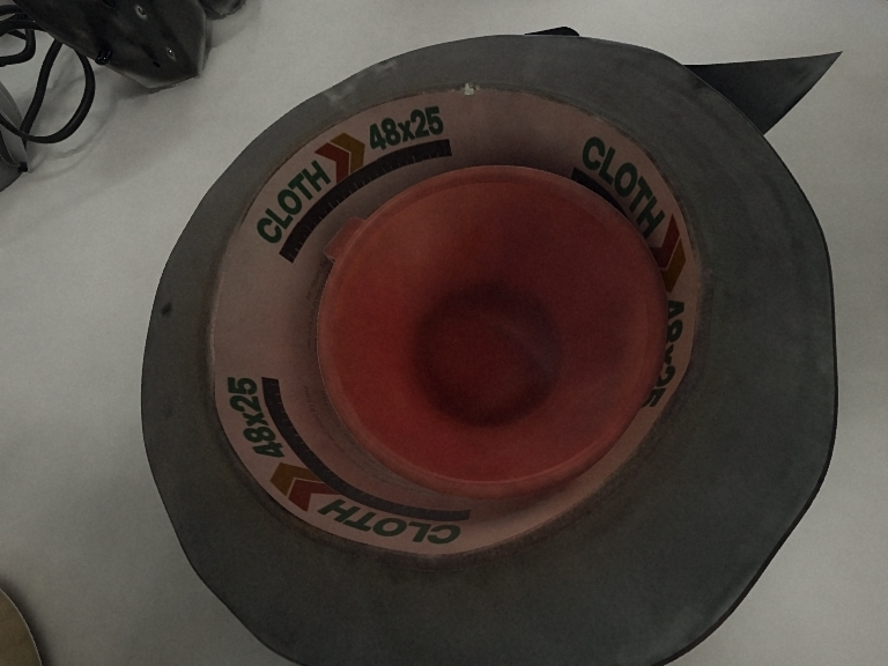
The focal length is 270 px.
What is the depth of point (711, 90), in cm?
3.9
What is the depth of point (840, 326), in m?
0.07
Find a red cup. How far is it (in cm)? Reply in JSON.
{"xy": [520, 362], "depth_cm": 8.1}
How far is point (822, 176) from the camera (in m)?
0.08
